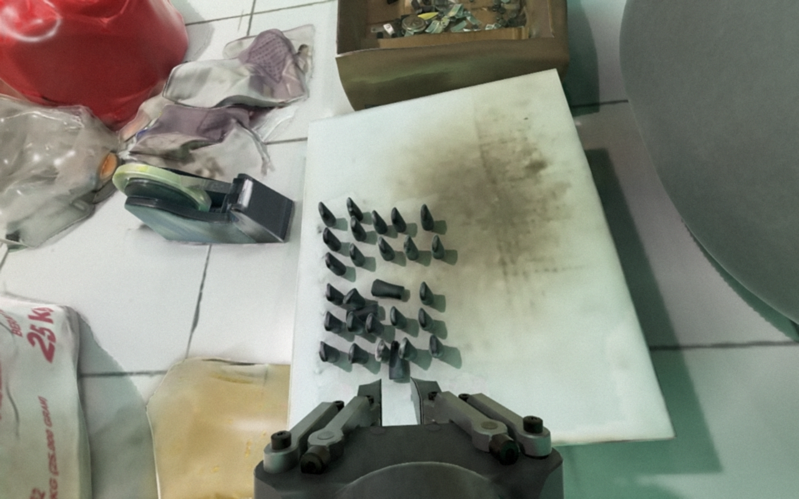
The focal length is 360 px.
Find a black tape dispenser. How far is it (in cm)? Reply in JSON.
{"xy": [166, 207], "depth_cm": 40.3}
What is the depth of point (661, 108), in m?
0.32
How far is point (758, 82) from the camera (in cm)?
23.0
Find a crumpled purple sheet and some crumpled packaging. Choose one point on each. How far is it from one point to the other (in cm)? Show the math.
Crumpled purple sheet: at (182, 126), depth ≈ 52.5 cm
Crumpled packaging: at (281, 81), depth ≈ 55.4 cm
Difference in the image plane ≈ 15.7 cm
Depth difference = 55.4 - 52.5 = 2.9 cm
Distance = √(difference in the image plane² + depth difference²) = √(15.7² + 2.9²) = 16.0 cm
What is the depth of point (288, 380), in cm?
36.4
